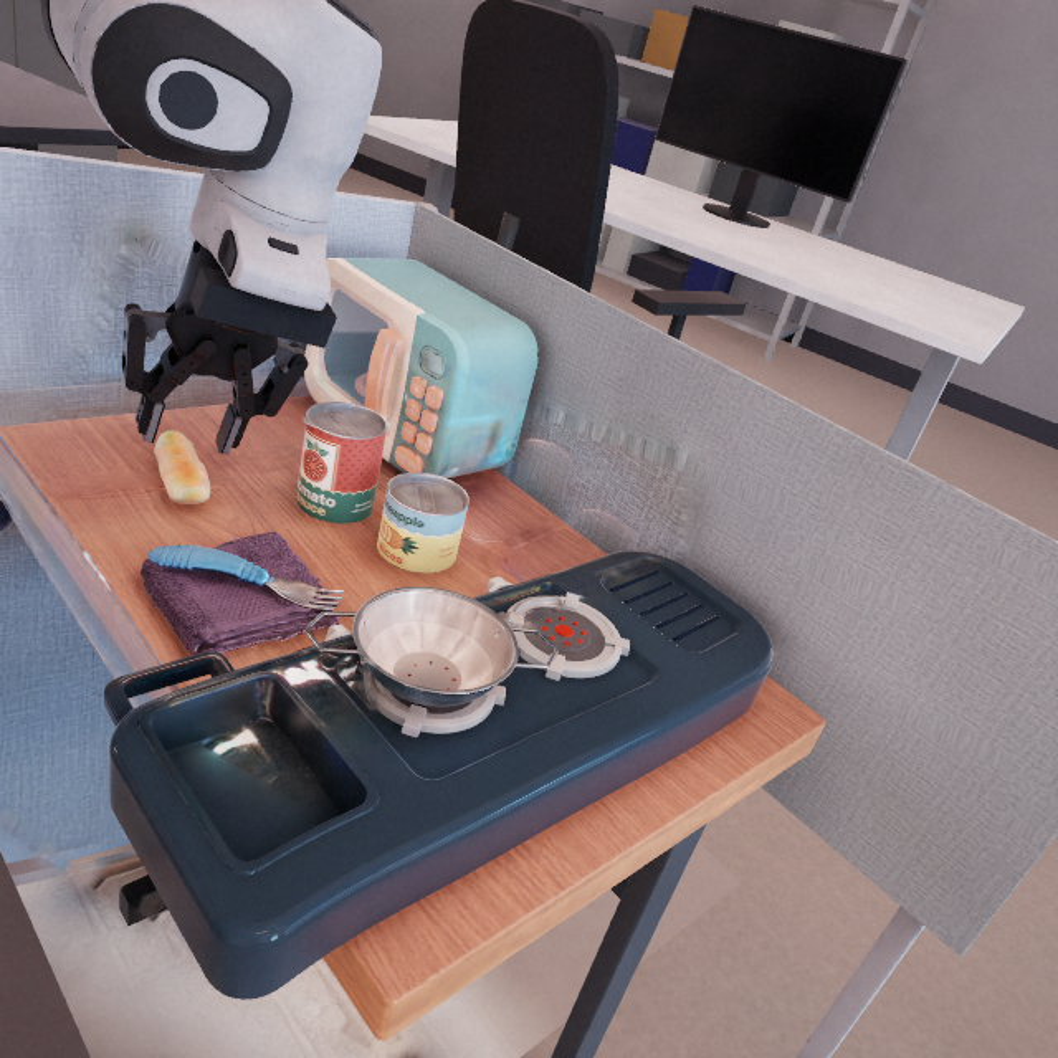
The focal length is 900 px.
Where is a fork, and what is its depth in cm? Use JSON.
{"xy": [192, 552], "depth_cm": 61.9}
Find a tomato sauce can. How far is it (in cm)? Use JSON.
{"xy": [343, 452], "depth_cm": 71.1}
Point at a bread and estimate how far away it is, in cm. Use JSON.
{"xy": [167, 450], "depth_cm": 74.0}
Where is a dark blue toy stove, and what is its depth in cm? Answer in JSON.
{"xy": [237, 774], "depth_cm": 48.6}
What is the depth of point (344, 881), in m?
0.411
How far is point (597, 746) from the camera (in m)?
0.525
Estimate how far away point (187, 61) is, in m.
0.504
